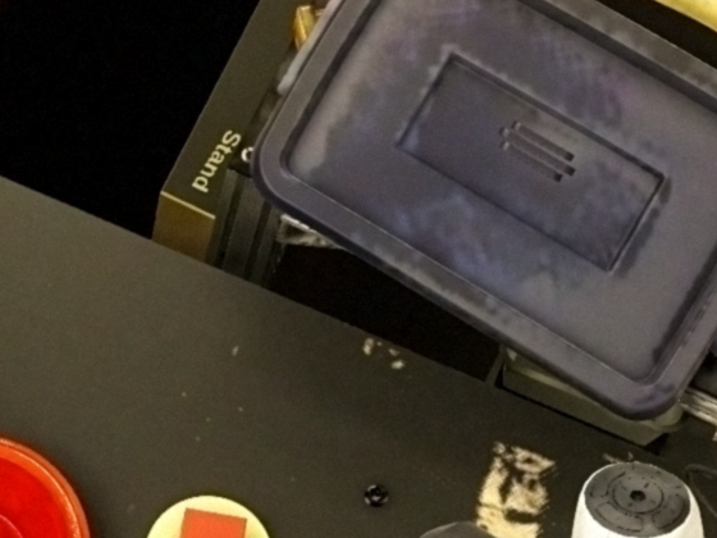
* **measured distance the point at (x=498, y=436) to the dark bin lid at pixel (x=459, y=186):** 0.7 feet
* **direct distance the point at (x=380, y=223)–the point at (x=462, y=264):** 0.2 feet
* **farther from lens, the point at (x=365, y=320) or the point at (x=461, y=95):** The point at (x=365, y=320)
* **Euclidean distance the point at (x=461, y=95) to the point at (x=365, y=320):** 2.8 feet
* **the point at (x=649, y=361) to the point at (x=707, y=310) straight line:** 0.2 feet
